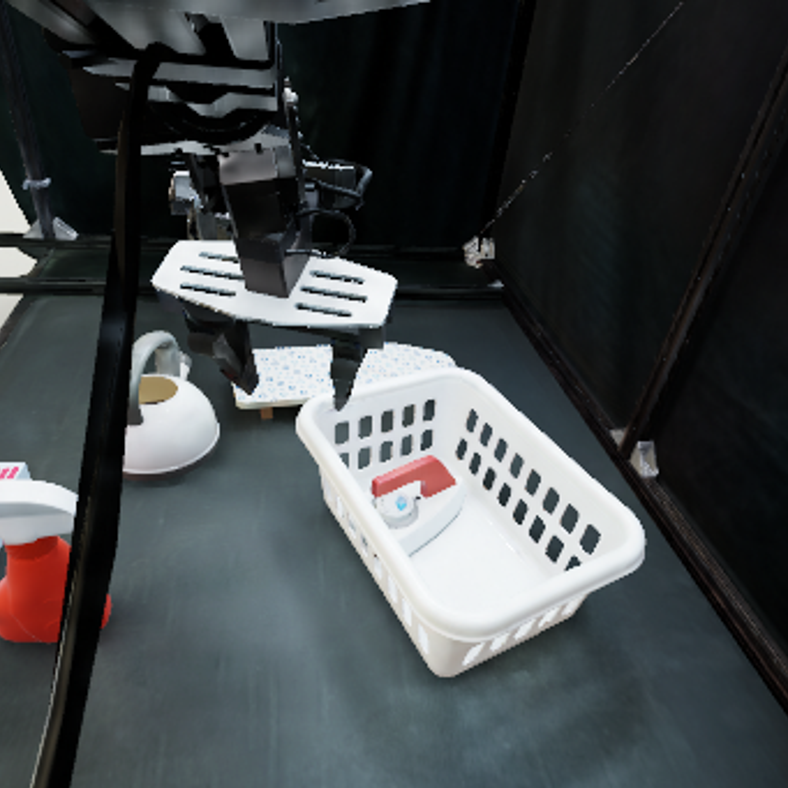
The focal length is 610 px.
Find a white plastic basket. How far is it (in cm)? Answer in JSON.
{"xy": [479, 583], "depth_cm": 54.5}
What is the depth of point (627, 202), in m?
0.718
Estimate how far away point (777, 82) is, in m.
0.474
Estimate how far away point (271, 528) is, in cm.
57.8
